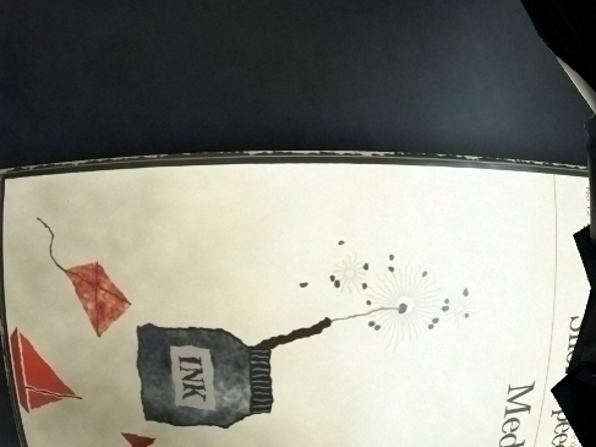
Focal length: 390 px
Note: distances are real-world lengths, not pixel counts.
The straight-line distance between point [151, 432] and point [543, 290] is ten centimetres.
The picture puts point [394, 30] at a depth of ten centimetres.
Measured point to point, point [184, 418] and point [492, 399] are seven centimetres apart.
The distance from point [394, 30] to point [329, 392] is ten centimetres.
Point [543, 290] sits eight centimetres from the camera.
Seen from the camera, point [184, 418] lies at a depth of eight centimetres.
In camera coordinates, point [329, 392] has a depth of eight centimetres.
